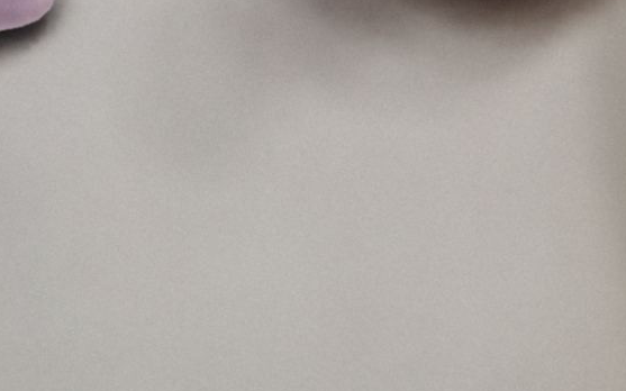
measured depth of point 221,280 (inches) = 8
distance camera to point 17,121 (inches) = 8
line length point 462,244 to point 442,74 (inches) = 1
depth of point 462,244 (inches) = 8
